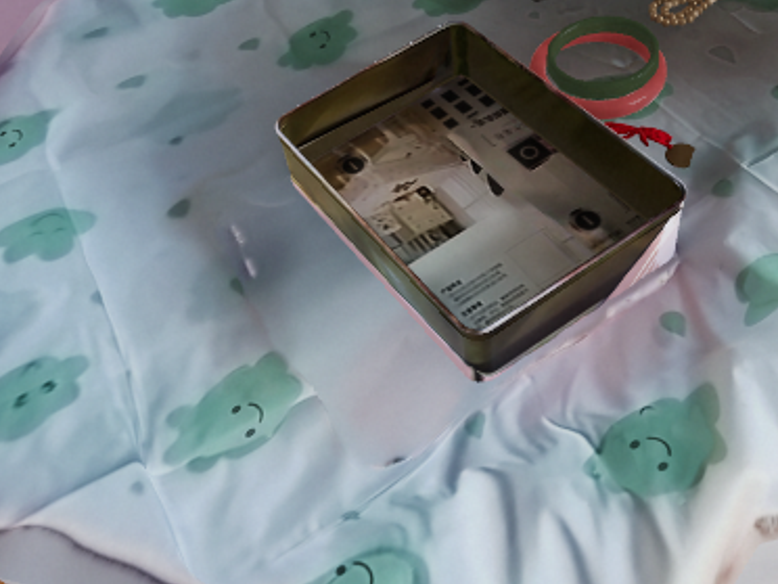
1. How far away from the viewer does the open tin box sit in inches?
25.7
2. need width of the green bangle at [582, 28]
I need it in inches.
2.7
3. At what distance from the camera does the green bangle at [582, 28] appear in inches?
25.4
